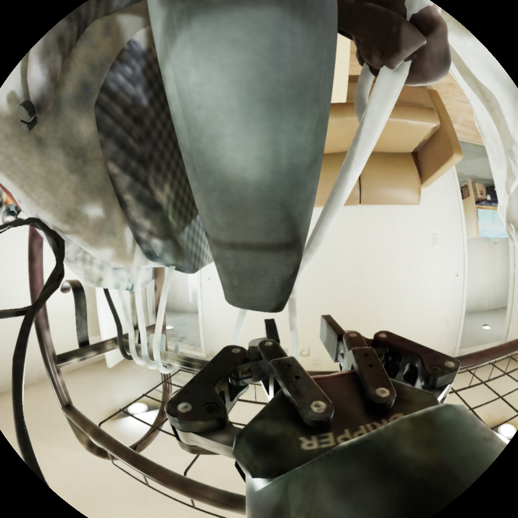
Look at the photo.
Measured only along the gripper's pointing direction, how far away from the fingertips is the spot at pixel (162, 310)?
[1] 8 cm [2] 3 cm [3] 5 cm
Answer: 3
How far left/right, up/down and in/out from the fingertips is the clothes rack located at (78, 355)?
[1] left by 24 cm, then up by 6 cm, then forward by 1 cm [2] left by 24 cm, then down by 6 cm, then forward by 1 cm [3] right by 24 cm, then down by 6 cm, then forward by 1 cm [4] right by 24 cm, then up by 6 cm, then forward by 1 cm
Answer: 2
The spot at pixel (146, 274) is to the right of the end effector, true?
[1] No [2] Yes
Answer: 1
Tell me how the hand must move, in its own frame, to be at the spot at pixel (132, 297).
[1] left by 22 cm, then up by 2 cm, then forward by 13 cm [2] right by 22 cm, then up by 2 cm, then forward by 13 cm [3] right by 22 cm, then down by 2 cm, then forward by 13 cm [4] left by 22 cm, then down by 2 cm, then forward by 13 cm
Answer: 4
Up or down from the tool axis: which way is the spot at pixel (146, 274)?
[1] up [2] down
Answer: 1
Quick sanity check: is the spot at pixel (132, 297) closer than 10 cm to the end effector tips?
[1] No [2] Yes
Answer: 1
